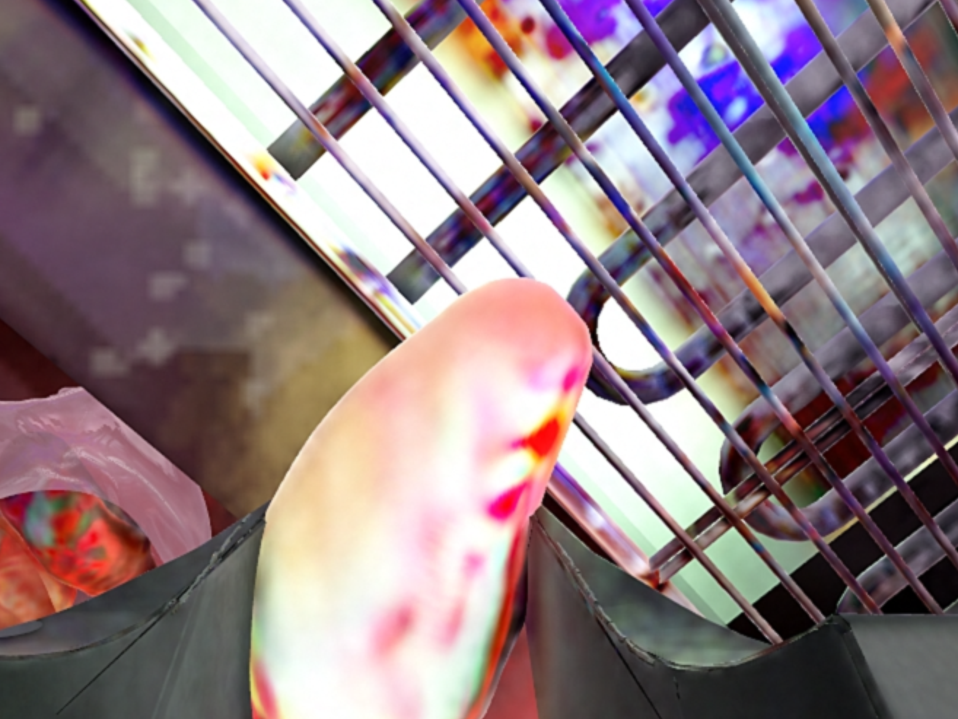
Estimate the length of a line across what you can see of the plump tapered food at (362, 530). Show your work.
True size ~ 5.0 cm
Edge pixels: (268, 506), (527, 574)
Size in pixels = sqrt((527 - 268)**2 + (574 - 506)**2) = 268 px
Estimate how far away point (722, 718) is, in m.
0.051
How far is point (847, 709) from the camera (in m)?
0.036
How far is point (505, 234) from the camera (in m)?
0.370
